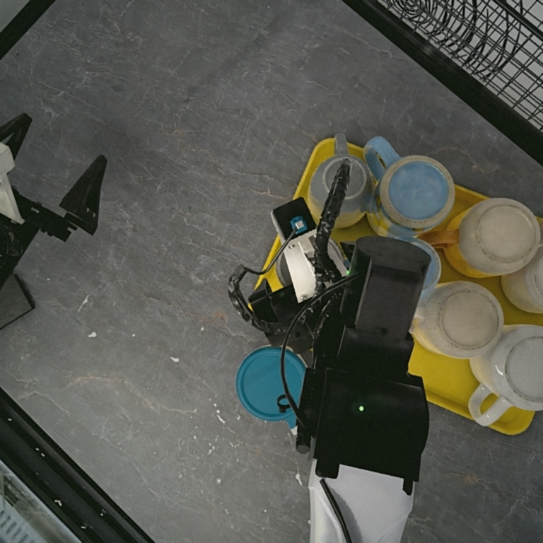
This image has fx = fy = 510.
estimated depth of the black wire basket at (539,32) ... 289mm
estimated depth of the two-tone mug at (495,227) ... 573mm
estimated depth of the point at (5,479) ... 678mm
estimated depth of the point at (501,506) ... 644mm
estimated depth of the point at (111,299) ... 692mm
